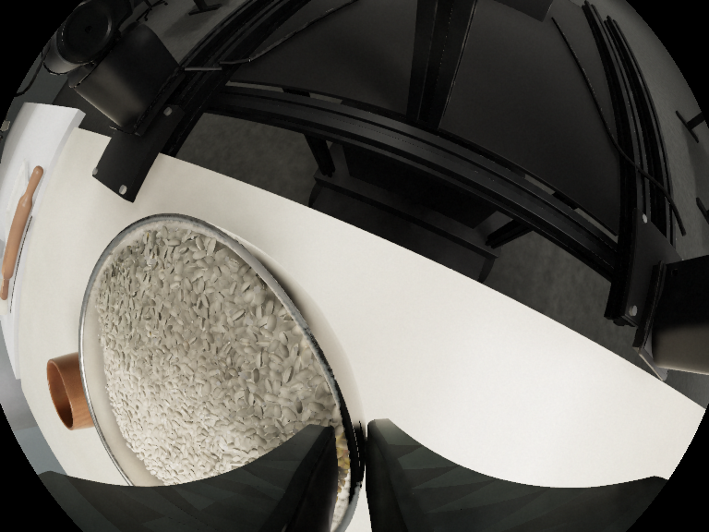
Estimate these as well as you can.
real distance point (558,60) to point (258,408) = 0.478m
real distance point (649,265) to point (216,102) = 0.502m
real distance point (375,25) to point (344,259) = 0.307m
